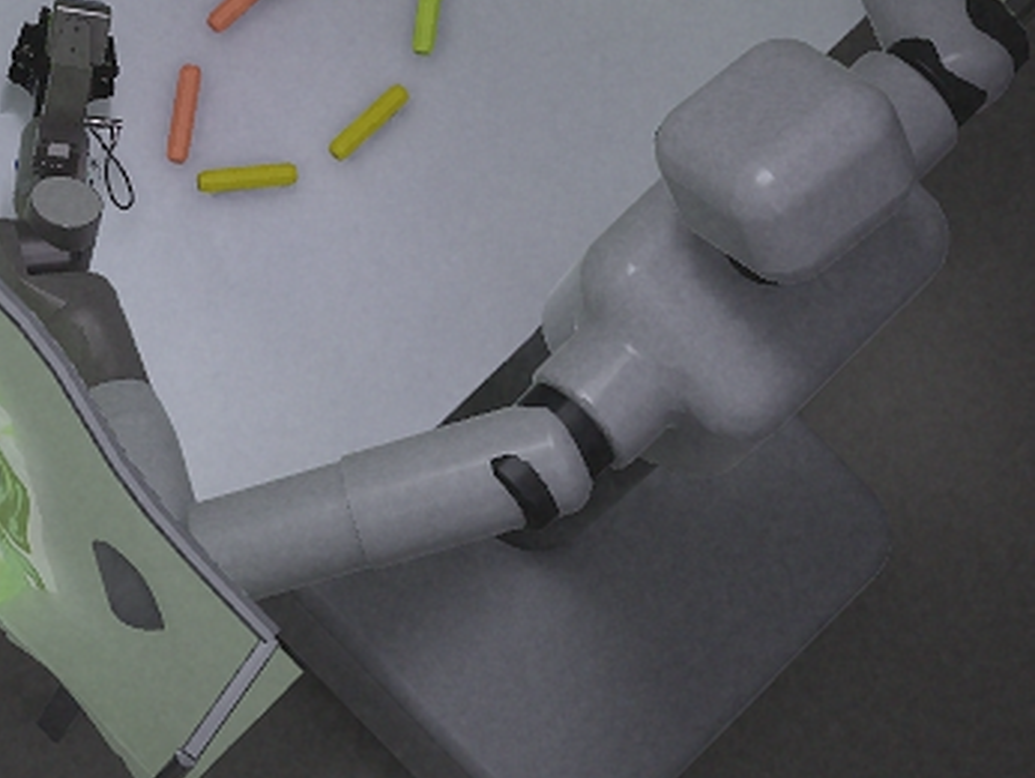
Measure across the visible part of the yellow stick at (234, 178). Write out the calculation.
Physical size ≈ 8.4 cm
Endpoints: (197, 182), (295, 173)
Apparent size = √((295 - 197)² + (182 - 173)²) = 98 px
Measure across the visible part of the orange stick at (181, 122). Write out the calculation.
Physical size ≈ 8.5 cm
Endpoints: (175, 163), (191, 66)
Apparent size = √((191 - 175)² + (163 - 66)²) = 98 px
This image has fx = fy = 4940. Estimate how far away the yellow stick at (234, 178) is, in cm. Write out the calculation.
Distance = focal length × physical size / apparent size = 4940 × 8.4 / 98 = 423.4 cm
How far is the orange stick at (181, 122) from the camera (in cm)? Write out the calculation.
Distance = focal length × physical size / apparent size = 4940 × 8.5 / 98 = 428.5 cm
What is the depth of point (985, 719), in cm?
493.0
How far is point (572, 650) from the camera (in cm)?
463.0
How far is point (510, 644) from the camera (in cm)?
462.3
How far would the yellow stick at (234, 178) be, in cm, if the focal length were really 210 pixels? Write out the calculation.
Distance = focal length × physical size / apparent size = 210 × 8.4 / 98 = 18.0 cm
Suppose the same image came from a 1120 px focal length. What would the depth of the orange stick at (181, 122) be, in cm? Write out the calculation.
Distance = focal length × physical size / apparent size = 1120 × 8.5 / 98 = 97.1 cm
